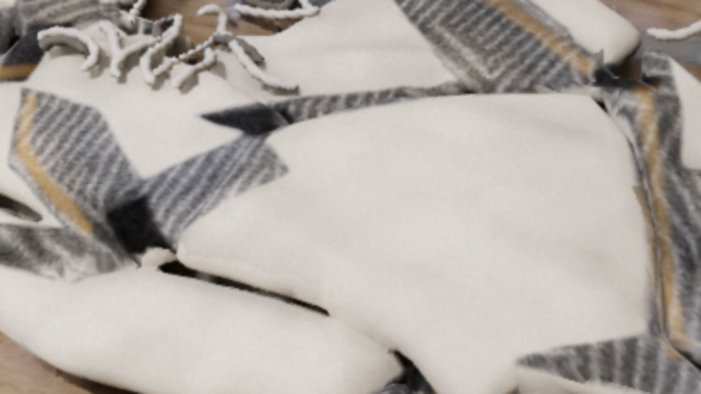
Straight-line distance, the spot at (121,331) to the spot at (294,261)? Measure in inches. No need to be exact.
3 inches.

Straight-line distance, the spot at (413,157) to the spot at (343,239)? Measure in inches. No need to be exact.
2 inches.

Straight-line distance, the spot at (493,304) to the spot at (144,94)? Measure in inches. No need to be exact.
8 inches.

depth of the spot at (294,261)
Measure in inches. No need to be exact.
14 inches.

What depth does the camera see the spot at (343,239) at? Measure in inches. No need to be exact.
14 inches.

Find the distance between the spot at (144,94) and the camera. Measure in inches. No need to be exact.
17 inches.

